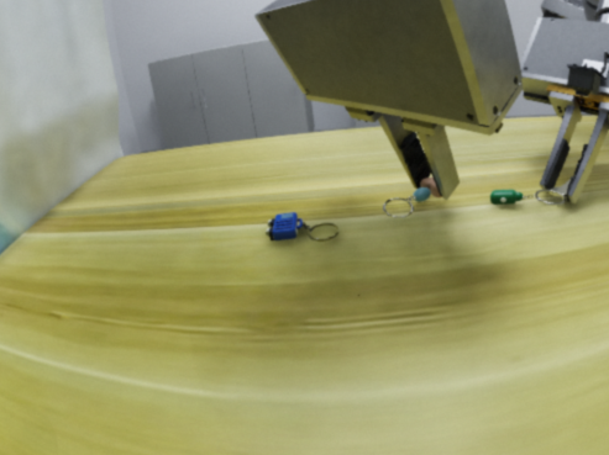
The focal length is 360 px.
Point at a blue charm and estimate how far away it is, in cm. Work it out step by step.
Location: (288, 225)
Endpoints: (268, 225), (338, 227)
Size in pixels = sqrt((338 - 268)**2 + (227 - 225)**2) = 70 px
Actual size ~ 5.7 cm
Depth = focal length * actual size / size in pixels = 360 * 5.7 / 70 = 29.3 cm
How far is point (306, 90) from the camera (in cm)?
27.4
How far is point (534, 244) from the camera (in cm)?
23.2
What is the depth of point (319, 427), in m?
0.132
